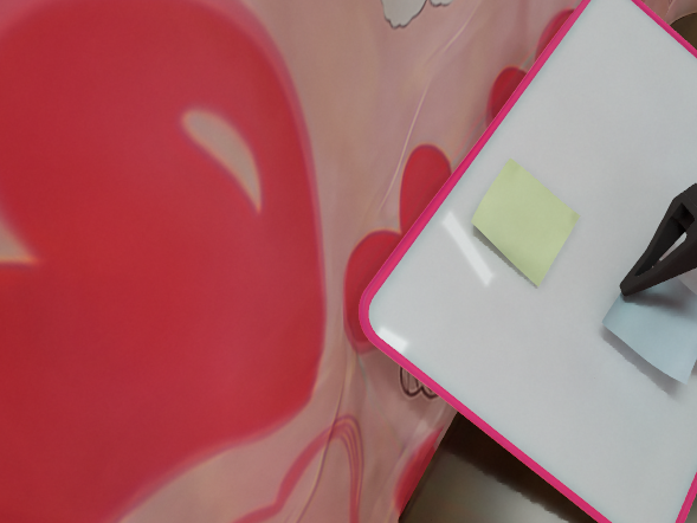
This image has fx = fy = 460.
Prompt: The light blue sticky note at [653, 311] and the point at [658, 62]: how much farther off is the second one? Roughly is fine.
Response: 7 centimeters.

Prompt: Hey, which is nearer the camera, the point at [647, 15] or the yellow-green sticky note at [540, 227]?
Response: The yellow-green sticky note at [540, 227].

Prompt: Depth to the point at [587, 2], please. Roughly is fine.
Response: 42 centimeters.

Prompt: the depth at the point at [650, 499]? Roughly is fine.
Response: 35 centimeters.

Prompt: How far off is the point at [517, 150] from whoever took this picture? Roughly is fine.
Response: 38 centimeters.

